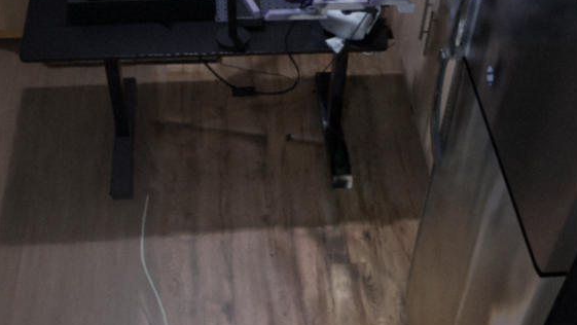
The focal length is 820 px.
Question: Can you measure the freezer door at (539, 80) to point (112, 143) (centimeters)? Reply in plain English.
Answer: The freezer door at (539, 80) and point (112, 143) are 222 cm apart.

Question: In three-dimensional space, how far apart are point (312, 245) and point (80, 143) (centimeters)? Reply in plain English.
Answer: distance from point (312, 245) to point (80, 143) is roughly 107 cm

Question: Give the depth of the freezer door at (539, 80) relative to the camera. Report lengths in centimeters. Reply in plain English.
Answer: The freezer door at (539, 80) appears at a camera distance of 158 cm.

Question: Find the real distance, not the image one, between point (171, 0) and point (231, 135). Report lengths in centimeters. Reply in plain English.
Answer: Point (171, 0) and point (231, 135) sit about 86 cm from each other.

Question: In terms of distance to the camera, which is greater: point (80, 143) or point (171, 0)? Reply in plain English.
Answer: Between point (171, 0) and point (80, 143), the one that lies farther from the camera is point (80, 143).

